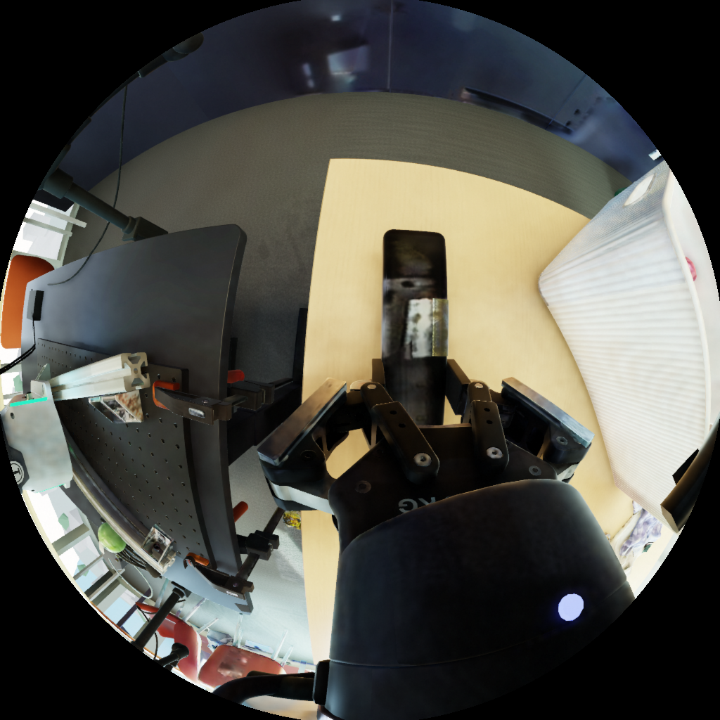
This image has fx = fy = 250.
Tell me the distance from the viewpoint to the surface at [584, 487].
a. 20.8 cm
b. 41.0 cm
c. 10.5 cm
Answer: a. 20.8 cm
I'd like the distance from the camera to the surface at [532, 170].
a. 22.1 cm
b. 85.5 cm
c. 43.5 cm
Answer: b. 85.5 cm
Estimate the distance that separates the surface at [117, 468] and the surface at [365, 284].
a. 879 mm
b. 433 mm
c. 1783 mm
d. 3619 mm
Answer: b. 433 mm
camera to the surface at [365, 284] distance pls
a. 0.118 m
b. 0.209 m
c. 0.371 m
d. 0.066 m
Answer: b. 0.209 m
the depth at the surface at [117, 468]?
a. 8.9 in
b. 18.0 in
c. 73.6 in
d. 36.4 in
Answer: a. 8.9 in
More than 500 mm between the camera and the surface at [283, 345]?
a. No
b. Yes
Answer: b. Yes
